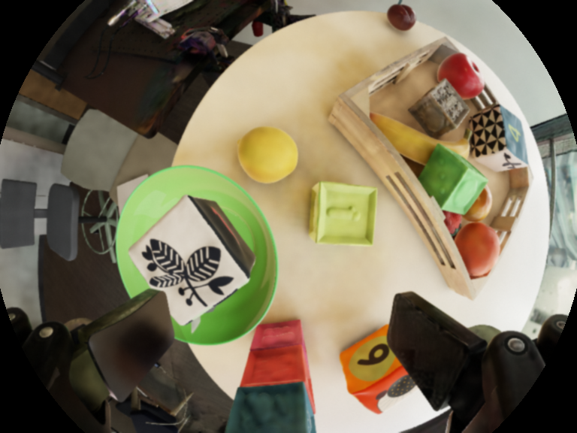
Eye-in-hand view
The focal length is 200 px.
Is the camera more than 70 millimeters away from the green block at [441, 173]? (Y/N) Y
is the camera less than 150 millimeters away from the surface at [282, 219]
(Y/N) N
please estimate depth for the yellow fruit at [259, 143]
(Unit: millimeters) Somewhere near 173 millimeters.
